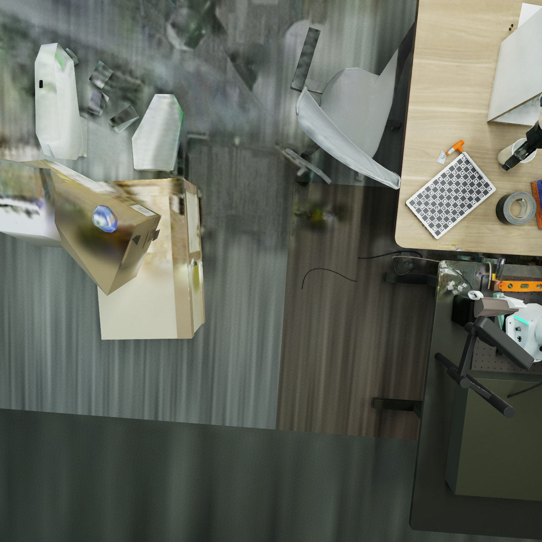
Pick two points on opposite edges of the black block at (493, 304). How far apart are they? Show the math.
Physical size ≈ 24.7 cm
Edge pixels: (452, 311), (523, 300)
Size in pixels = √((523 - 452)² + (311 - 300)²) = 72 px
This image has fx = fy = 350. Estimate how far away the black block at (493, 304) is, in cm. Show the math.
Distance = focal length · physical size / size in pixels = 350 · 24.7 / 72 = 120.1 cm
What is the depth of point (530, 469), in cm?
132.5
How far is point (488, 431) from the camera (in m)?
1.313
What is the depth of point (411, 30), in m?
1.555
